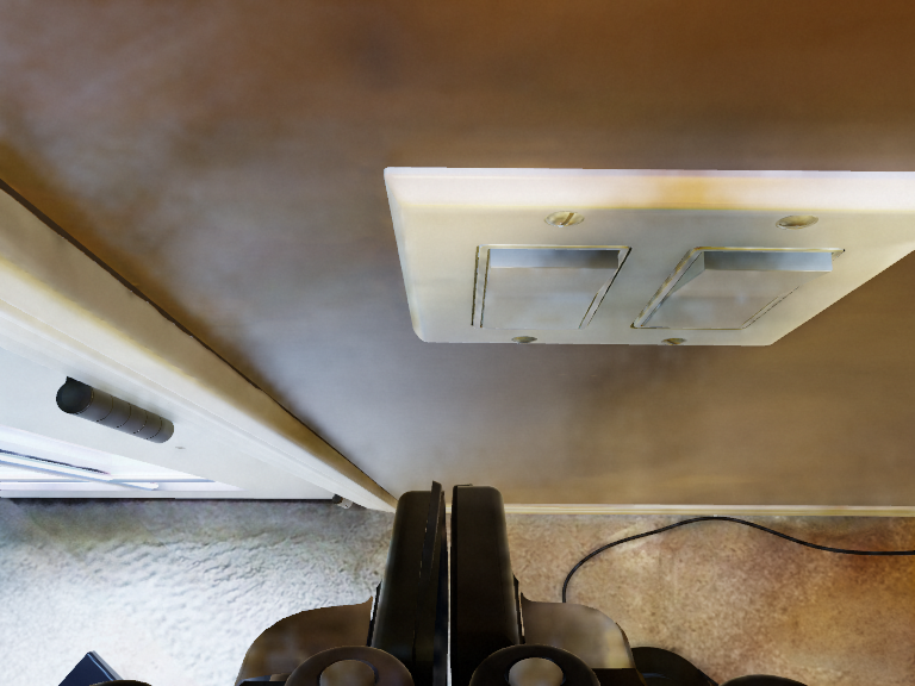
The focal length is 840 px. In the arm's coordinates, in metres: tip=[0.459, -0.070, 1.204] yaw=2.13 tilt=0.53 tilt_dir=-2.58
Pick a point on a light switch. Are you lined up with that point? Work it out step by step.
Light switch: at (529, 300)
Going straight down, the gripper lands at: (455, 548)
Gap right in the image ~ 0.019 m
Gap up in the image ~ 0.062 m
Image right, in the arm's axes = (cos(yaw), sin(yaw)) = (cos(2.13), sin(2.13)) = (-0.531, 0.848)
Image up, in the arm's axes = (-sin(yaw), cos(yaw)) = (-0.848, -0.531)
Move = gap right * image right + gap up * image up = 0.019 * (-0.531, 0.848) + 0.062 * (-0.848, -0.531) = (-0.063, -0.017) m
New position = tip + move = (0.459, -0.070) + (-0.063, -0.017) = (0.396, -0.087) m
Length of the move = sqrt((-0.063)**2 + (-0.017)**2) = 0.065 m
Lined up (within 0.02 m)? 0.065 >= 0.02, so no
